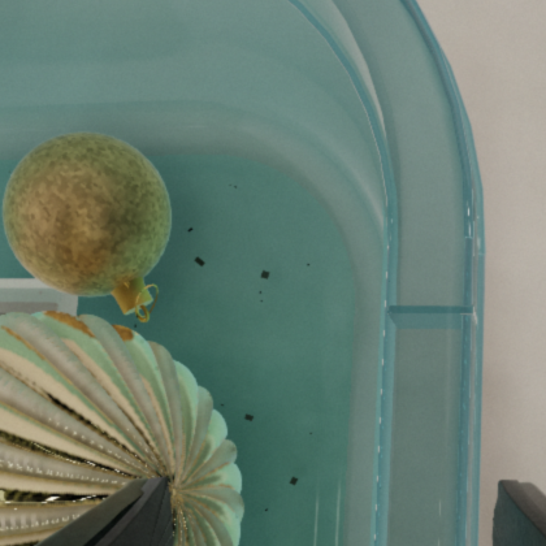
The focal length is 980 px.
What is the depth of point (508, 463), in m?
0.225
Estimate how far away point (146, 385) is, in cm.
18.2
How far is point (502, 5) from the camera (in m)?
0.248
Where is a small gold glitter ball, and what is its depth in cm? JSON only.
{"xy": [104, 228], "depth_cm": 21.7}
